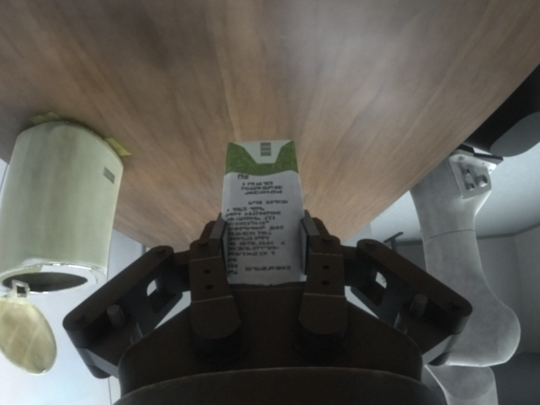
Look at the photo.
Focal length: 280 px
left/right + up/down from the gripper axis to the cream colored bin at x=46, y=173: 0.193 metres left / 0.031 metres up.
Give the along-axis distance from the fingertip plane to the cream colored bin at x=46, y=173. 0.053 metres.
